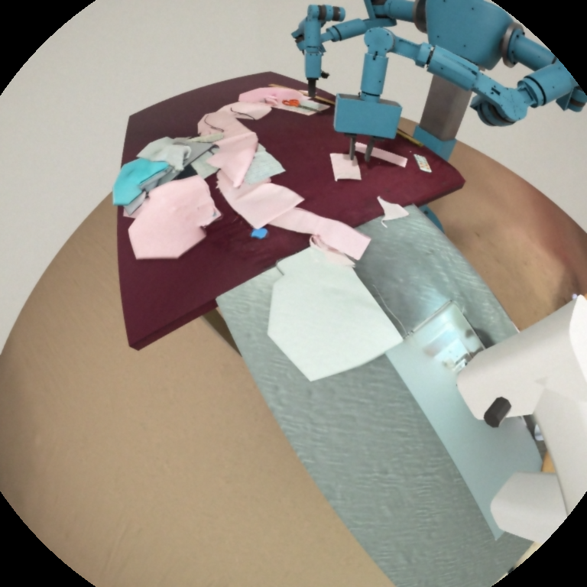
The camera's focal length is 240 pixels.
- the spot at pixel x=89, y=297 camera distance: 52.9 in
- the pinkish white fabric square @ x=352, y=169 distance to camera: 21.7 in
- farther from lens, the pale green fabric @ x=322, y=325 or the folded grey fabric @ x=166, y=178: the folded grey fabric
